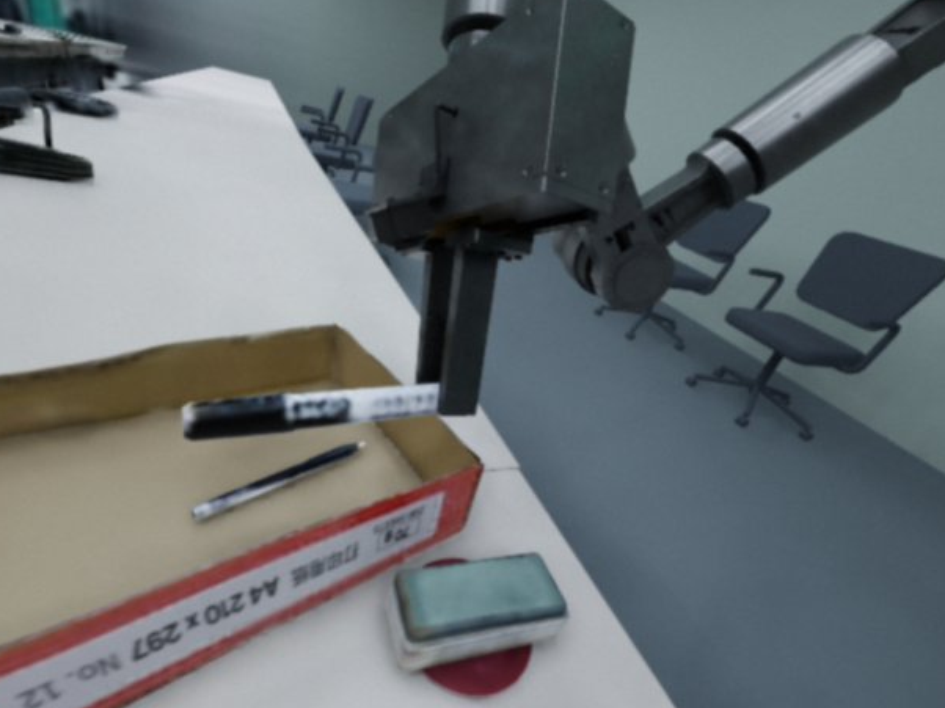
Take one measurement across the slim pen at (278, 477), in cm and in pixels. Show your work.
True size ≈ 14.5 cm
Edge pixels: (191, 515), (364, 442)
Size in pixels = √((364 - 191)² + (515 - 442)²) = 188 px
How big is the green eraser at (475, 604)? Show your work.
True size ≈ 11.1 cm
Edge pixels: (388, 624), (556, 586)
Size in pixels = √((556 - 388)² + (624 - 586)²) = 172 px
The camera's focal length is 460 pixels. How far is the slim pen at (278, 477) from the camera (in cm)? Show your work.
Depth = focal length · true size / size in pixels = 460 · 14.5 / 188 = 35.5 cm
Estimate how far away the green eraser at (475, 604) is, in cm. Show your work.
Depth = focal length · true size / size in pixels = 460 · 11.1 / 172 = 29.7 cm
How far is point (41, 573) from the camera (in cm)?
26.7
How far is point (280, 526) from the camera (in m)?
0.329
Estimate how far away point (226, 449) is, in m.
0.381
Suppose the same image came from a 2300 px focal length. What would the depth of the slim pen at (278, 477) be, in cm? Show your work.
Depth = focal length · true size / size in pixels = 2300 · 14.5 / 188 = 177.4 cm
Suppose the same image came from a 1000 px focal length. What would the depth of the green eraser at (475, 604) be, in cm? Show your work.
Depth = focal length · true size / size in pixels = 1000 · 11.1 / 172 = 64.5 cm
